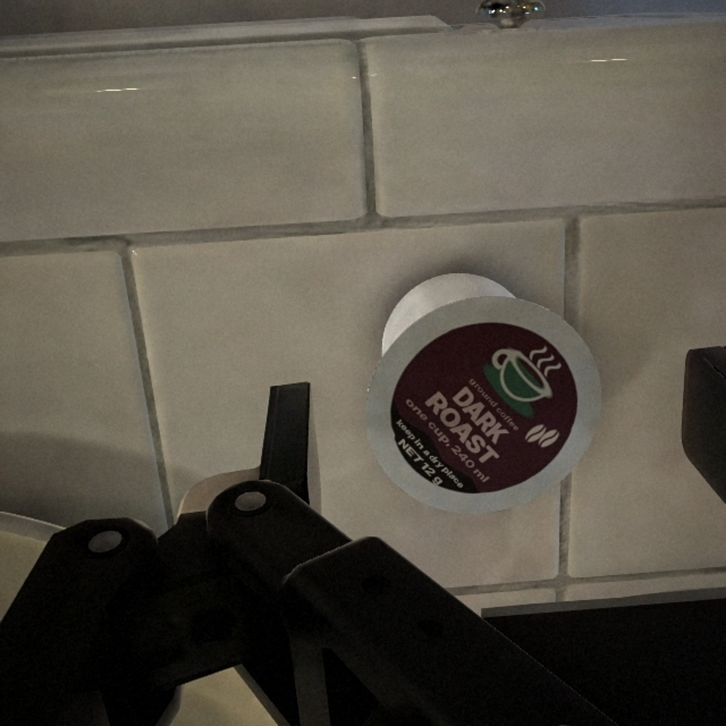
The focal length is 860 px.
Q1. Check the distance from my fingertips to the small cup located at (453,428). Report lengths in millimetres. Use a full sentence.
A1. The small cup located at (453,428) sits 19 millimetres from the gripper's fingertips.

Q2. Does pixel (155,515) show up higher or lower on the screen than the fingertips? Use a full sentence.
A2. In the frame, pixel (155,515) appears lower than the fingertips.

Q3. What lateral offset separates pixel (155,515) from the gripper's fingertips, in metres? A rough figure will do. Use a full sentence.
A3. The lateral move that lines the hand up with pixel (155,515) is 0.08 metres left.

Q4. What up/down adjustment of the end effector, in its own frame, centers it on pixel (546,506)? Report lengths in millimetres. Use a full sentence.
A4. In the gripper's own frame, the vertical correction needed to align with pixel (546,506) is 62 millimetres down.

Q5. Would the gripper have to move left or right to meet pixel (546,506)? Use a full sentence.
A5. Compared with the jaws, pixel (546,506) is off to the right.

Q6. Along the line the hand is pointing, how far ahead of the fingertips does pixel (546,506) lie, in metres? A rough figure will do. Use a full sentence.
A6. The gripper's remaining advance to be level with pixel (546,506) is 0.06 metres.

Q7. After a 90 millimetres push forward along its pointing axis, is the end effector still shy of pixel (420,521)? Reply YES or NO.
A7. NO

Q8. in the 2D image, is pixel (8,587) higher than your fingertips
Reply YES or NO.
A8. NO.

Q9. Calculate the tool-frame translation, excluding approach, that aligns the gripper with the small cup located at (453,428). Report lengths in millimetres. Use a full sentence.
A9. The sideways and vertical offset from the gripper's axis to the small cup located at (453,428) is 5 millimetres left and 13 millimetres down.

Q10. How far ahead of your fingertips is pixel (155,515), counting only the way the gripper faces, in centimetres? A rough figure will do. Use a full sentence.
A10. Along where the gripper points, the separation between its tips and pixel (155,515) is 6 centimetres.

